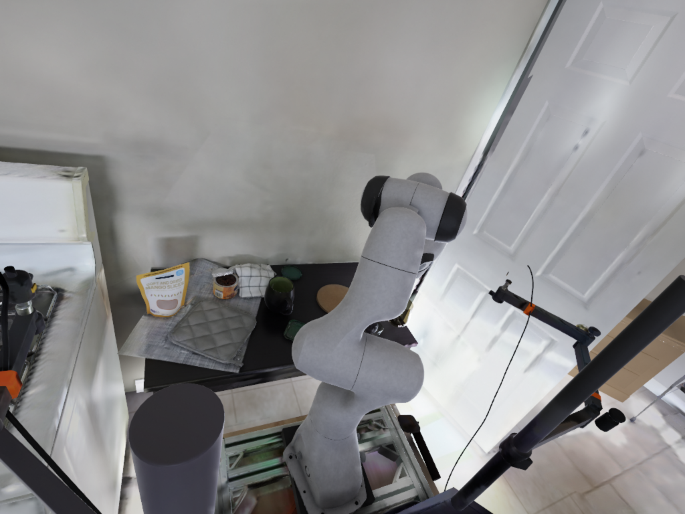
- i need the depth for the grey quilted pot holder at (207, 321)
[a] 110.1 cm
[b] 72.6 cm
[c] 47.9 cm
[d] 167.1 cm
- [a]
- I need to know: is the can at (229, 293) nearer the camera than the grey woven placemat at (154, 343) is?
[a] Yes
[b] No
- [b]
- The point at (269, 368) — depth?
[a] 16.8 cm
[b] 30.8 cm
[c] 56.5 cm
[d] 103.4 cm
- [d]
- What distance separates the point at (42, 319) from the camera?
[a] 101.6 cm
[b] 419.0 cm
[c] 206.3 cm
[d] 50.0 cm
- [d]
